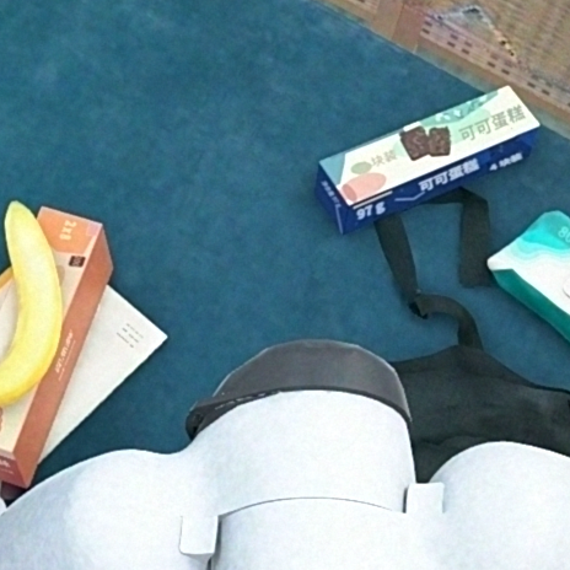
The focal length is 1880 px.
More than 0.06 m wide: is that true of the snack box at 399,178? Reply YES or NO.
YES
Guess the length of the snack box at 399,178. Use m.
about 0.22 m
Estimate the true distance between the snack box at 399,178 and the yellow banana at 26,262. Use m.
about 0.36 m
